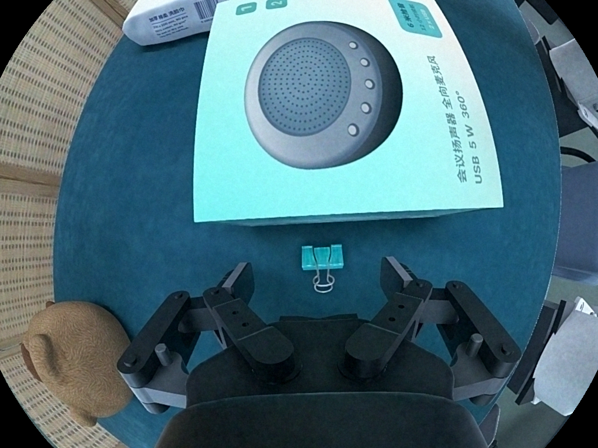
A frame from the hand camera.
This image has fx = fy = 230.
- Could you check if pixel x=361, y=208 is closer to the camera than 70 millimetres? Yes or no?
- no
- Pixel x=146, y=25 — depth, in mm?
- 158 millimetres
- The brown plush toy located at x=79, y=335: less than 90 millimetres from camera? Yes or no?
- no
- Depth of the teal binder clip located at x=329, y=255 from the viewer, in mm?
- 175 millimetres
